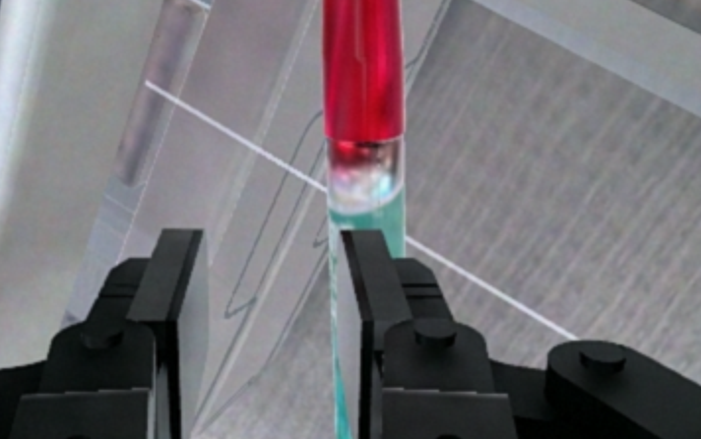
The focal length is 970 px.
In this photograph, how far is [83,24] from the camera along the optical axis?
13.1 cm

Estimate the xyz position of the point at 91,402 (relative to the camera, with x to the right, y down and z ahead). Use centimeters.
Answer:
(-2.4, 1.7, 9.1)

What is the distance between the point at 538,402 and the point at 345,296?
0.040m

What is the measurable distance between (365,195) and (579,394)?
0.082 meters

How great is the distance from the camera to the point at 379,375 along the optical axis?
0.389ft

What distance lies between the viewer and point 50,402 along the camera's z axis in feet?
0.297

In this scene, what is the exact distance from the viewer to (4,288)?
0.488 ft

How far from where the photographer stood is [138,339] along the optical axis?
0.114m

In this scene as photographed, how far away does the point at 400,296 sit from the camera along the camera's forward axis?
13.0 centimetres

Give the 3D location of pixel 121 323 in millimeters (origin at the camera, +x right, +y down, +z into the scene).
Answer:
(-27, 12, 114)

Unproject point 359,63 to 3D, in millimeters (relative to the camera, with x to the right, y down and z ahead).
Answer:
(2, -28, 174)

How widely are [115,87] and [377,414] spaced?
65 mm

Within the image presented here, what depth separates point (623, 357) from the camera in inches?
4.34

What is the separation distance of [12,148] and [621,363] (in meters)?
0.083

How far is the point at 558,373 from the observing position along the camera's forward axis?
109mm

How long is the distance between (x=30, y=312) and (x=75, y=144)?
0.033 meters

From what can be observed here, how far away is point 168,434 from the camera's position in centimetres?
12.5
